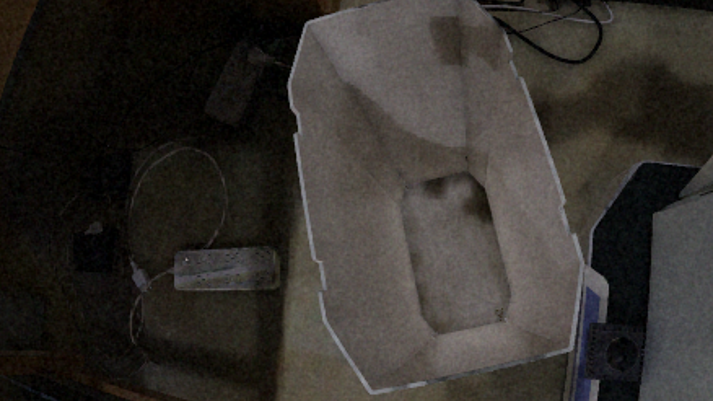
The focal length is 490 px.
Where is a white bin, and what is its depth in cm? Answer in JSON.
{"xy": [376, 139], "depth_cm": 62.8}
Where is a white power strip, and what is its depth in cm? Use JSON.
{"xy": [236, 274], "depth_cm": 79.8}
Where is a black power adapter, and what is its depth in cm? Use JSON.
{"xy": [100, 253], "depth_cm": 85.1}
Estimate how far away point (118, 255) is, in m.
0.863
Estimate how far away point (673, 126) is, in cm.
81.1
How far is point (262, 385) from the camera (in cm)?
77.8
